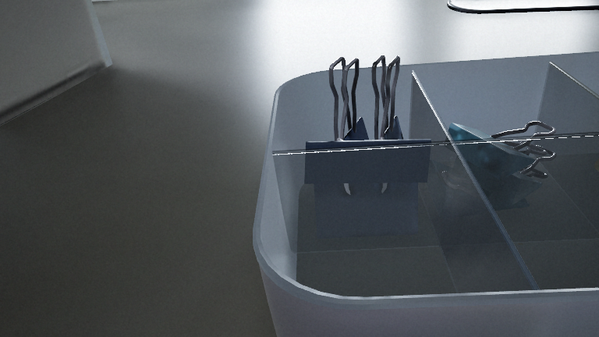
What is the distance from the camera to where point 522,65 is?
0.529ft

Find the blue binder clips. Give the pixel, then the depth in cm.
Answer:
(393, 126), 16.1 cm

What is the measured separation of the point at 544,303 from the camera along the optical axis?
72mm

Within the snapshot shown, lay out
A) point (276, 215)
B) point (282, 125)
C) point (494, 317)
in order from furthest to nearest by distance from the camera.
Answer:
point (282, 125)
point (276, 215)
point (494, 317)

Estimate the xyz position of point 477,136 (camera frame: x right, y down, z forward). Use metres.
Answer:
(0.055, -0.010, 0.136)

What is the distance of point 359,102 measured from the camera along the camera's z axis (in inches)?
6.68

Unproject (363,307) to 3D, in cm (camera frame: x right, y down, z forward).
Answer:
(1.1, 2.3, 7.3)

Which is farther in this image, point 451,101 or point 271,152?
point 451,101

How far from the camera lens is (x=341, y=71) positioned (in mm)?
164

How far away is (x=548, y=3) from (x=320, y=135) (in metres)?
0.31

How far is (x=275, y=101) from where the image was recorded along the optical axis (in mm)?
144

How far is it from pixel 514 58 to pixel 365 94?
0.06 m

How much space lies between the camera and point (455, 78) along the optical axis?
0.16m

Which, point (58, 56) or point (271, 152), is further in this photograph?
point (58, 56)

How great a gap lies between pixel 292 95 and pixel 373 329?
10.1cm

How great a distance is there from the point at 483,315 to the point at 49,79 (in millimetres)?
281

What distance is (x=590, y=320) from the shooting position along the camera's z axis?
0.07 metres

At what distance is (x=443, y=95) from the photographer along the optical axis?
0.17 meters
